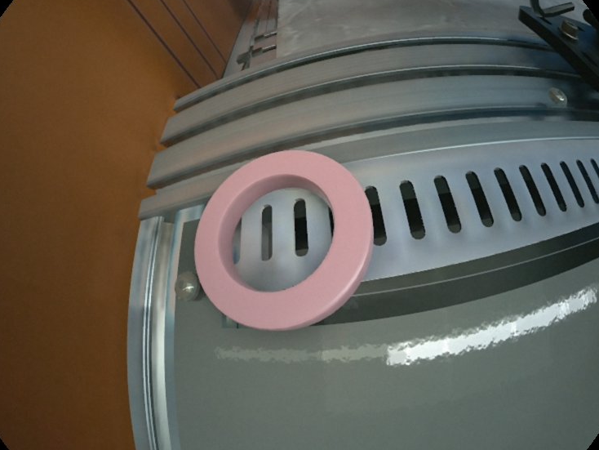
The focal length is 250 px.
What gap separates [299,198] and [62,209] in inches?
3.55

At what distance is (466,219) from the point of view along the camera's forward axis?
6.0cm

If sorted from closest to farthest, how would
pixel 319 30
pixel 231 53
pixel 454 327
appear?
pixel 454 327
pixel 319 30
pixel 231 53

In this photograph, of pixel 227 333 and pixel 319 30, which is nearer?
pixel 227 333

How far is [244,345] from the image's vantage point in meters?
0.066

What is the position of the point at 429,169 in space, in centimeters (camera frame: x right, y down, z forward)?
(4.0, -1.7, 6.9)

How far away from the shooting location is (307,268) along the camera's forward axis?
6.9 cm

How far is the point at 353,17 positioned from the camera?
0.411ft

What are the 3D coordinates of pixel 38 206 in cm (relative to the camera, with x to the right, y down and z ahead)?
(-9.2, -0.7, 5.4)

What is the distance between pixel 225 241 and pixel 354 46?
116 millimetres

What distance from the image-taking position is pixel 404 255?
0.203ft

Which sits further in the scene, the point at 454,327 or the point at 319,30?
the point at 319,30

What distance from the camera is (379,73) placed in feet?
0.307

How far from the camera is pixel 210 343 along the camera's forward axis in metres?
0.070

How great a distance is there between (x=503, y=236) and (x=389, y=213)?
0.035 metres

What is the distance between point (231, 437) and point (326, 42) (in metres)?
0.187

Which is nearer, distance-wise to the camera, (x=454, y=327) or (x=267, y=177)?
(x=454, y=327)

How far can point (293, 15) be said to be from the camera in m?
0.153

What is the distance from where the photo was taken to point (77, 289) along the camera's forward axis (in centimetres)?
6.6

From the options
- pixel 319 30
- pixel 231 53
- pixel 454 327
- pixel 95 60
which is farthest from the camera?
pixel 231 53

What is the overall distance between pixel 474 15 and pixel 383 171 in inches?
6.26

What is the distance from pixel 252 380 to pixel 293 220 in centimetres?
4.9

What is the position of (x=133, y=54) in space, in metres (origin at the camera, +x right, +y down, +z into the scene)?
(-0.097, -0.100, 0.100)
